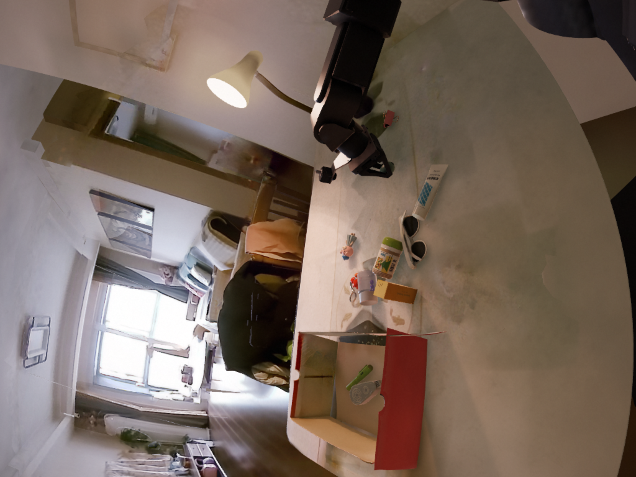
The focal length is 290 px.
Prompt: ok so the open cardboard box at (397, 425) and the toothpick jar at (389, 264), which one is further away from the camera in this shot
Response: the toothpick jar

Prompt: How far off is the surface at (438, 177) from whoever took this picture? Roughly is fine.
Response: 51 centimetres

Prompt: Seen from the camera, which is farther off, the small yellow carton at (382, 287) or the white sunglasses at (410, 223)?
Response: the white sunglasses

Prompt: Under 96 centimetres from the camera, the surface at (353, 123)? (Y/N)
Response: Y

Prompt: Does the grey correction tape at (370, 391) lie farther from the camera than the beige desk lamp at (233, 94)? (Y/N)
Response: N

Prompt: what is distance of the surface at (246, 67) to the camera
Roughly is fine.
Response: 72 centimetres

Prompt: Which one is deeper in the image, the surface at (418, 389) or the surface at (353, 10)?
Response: the surface at (418, 389)

